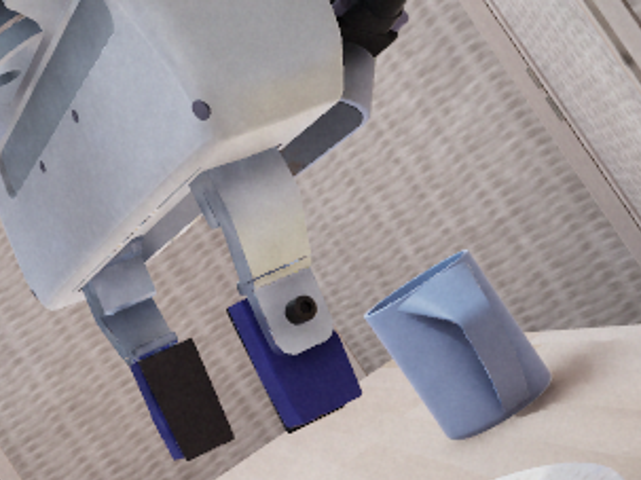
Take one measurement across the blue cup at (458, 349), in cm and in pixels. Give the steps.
Actual span ≈ 7.6 cm
Endpoints: (410, 382), (511, 314)
Span in the image = √((511 - 410)² + (382 - 314)²) = 122 px
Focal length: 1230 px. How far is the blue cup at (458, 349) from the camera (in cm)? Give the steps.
Depth = focal length · actual span / span in the image = 1230 · 7.6 / 122 = 76.6 cm
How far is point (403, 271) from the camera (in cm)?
128.2
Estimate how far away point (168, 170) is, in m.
0.29
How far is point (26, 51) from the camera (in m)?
0.34
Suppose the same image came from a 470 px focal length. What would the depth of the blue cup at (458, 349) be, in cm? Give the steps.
Depth = focal length · actual span / span in the image = 470 · 7.6 / 122 = 29.3 cm
